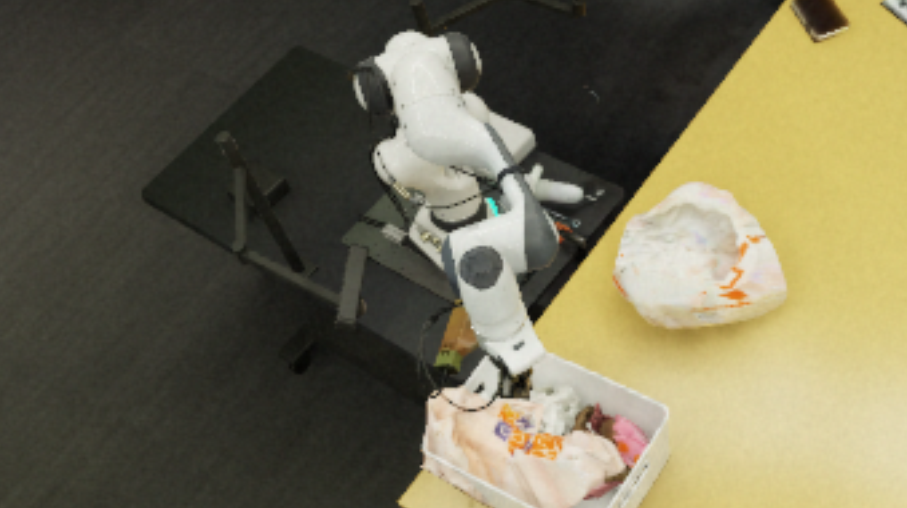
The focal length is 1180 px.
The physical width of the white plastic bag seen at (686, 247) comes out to 0.30 m.
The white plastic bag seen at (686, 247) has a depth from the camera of 2.47 m.
